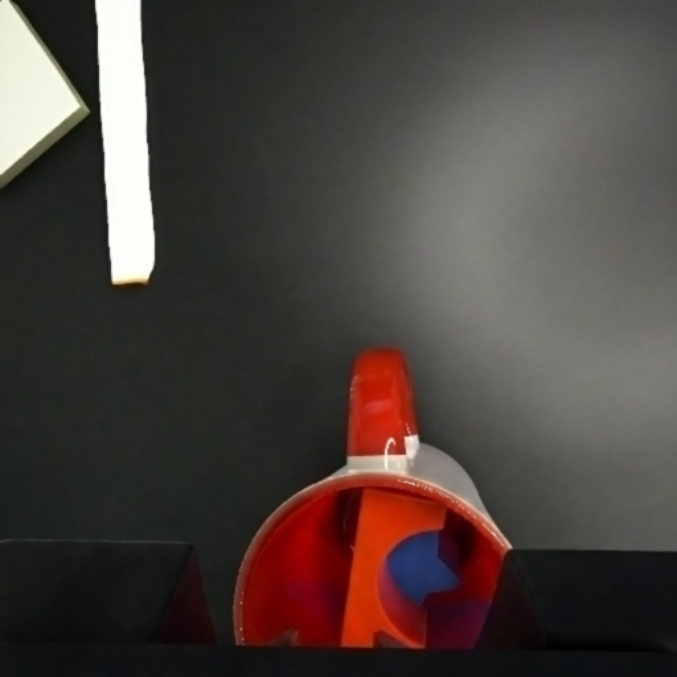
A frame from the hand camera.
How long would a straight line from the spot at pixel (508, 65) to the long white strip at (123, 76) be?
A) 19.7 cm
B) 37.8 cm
A
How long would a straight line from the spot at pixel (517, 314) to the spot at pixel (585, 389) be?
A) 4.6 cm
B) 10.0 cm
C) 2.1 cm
A
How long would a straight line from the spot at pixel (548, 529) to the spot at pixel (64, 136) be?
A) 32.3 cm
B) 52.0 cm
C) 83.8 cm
A
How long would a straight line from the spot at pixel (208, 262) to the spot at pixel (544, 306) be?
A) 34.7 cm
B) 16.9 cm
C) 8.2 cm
B
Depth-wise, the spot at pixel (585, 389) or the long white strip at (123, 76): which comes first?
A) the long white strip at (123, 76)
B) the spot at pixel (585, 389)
B
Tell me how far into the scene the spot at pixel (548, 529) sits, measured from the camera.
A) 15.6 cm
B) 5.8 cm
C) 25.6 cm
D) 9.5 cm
C
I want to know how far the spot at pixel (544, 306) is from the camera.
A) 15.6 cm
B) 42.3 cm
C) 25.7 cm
C
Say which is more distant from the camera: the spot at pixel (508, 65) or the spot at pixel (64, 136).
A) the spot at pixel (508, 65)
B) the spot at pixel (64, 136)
B
